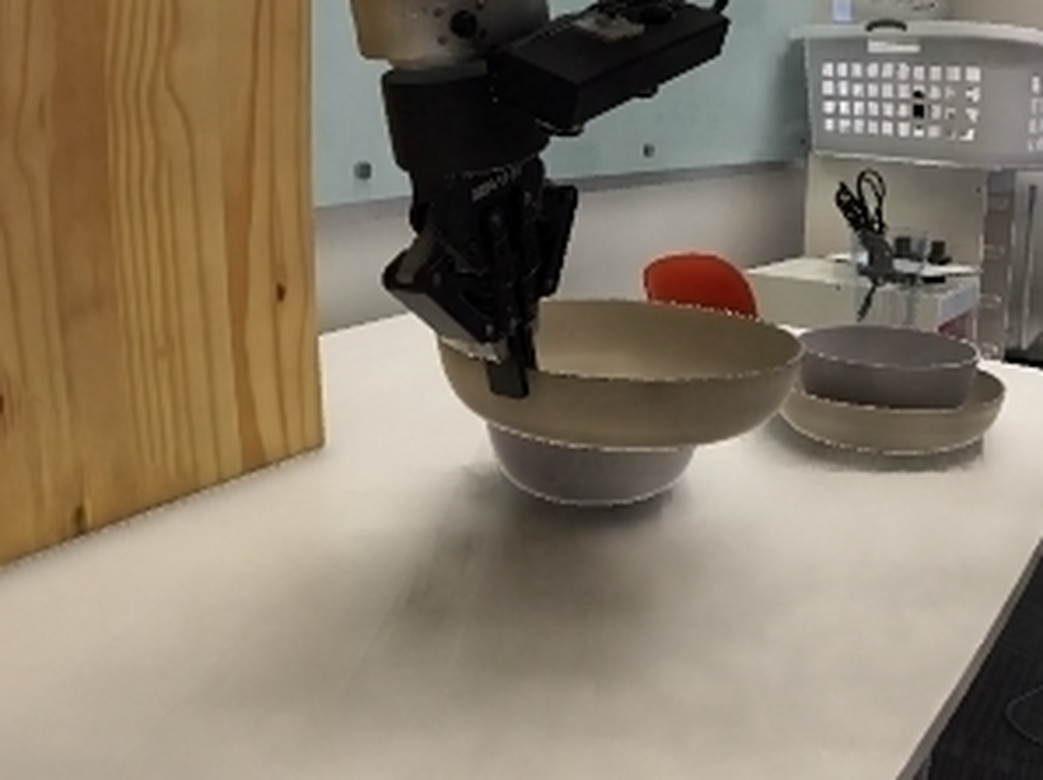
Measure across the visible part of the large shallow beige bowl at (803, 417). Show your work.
Real span ≈ 18.1 cm
Opposite edges: (791, 423), (1000, 407)
Span in pixels = √((1000 - 791)² + (423 - 407)²) = 210 px
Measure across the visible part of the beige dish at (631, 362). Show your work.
Real span ≈ 19.2 cm
Opposite edges: (444, 374), (798, 374)
Span in pixels = 798 - 444 = 354 px
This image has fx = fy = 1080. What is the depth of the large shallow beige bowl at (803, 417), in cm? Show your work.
Distance from the camera = focal length × real span / span in pixels = 1080 × 18.1 / 210 = 93.1 cm
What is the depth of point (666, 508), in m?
0.778
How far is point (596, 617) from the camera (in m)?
0.612
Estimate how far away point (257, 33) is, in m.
0.754
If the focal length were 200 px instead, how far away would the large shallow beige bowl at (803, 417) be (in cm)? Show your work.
Distance from the camera = focal length × real span / span in pixels = 200 × 18.1 / 210 = 17.2 cm
